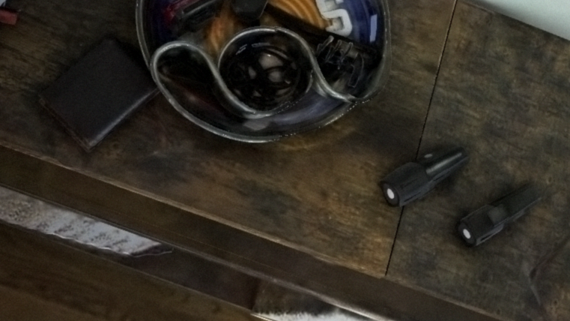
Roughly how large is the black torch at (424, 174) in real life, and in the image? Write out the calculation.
Real size ≈ 10.3 cm
Endpoints: (383, 195), (467, 153)
Apparent size = √((467 - 383)² + (195 - 153)²) = 94 px
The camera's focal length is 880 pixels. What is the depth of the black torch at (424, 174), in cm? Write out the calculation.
Depth = focal length × real size / apparent size = 880 × 10.3 / 94 = 96.4 cm
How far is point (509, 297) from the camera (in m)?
0.943
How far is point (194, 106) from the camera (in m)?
0.909
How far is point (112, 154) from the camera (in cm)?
90.0
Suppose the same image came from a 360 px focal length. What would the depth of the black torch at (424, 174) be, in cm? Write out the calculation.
Depth = focal length × real size / apparent size = 360 × 10.3 / 94 = 39.4 cm
